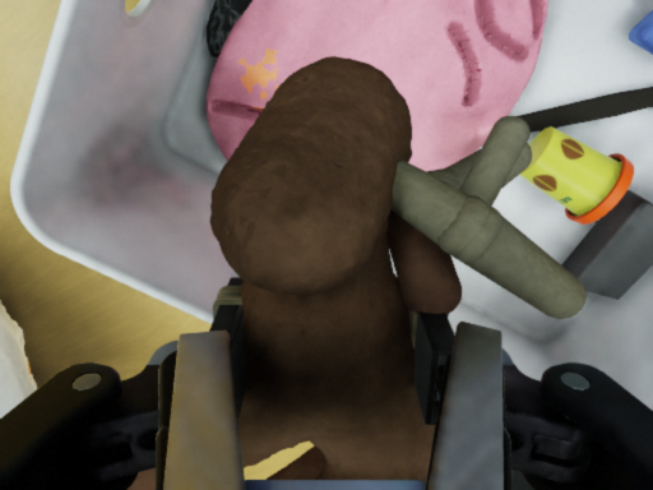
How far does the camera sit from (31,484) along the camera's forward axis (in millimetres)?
88

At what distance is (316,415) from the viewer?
0.125 m

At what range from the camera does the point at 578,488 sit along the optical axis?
3.86 inches

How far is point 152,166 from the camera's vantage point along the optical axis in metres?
0.304

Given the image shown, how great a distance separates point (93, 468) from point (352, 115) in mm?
88

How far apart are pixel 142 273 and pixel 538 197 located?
0.280 meters

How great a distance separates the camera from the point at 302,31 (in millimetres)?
288

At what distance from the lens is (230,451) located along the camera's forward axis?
69 mm

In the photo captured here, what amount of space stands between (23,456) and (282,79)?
263 mm

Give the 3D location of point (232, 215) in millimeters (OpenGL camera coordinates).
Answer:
(-18, 6, -93)

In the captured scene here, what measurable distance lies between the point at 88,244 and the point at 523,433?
191 mm

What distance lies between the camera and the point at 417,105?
1.004ft

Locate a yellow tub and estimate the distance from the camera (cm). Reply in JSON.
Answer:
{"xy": [583, 179], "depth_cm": 30.2}

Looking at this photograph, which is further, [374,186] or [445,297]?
[445,297]

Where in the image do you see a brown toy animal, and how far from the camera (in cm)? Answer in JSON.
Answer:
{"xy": [330, 151], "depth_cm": 9.3}

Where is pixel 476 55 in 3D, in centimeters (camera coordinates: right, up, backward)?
(9.1, 11.4, -29.0)

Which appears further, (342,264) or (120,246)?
(120,246)

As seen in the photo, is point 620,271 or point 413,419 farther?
point 620,271

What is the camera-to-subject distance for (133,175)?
0.282m
